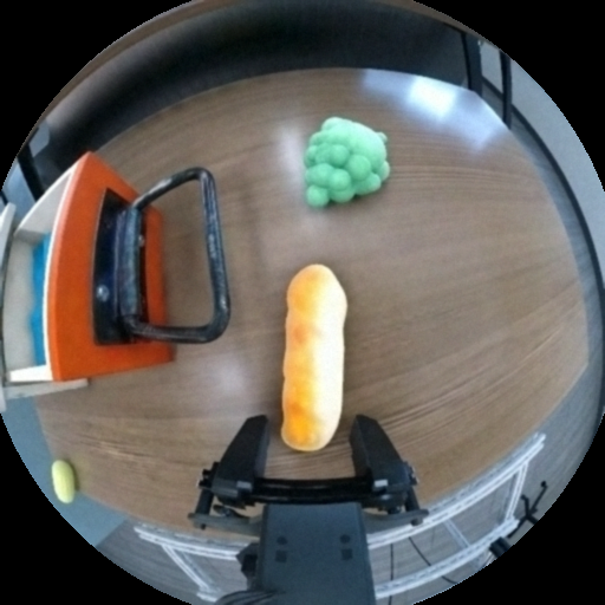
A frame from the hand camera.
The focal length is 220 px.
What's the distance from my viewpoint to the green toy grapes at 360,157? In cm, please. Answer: approx. 11 centimetres
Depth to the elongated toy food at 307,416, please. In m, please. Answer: approx. 0.10 metres
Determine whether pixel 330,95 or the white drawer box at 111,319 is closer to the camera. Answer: the white drawer box at 111,319
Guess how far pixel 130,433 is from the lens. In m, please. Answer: approx. 0.12 metres
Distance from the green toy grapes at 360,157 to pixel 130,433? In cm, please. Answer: approx. 26 centimetres
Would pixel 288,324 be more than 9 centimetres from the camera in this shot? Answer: yes
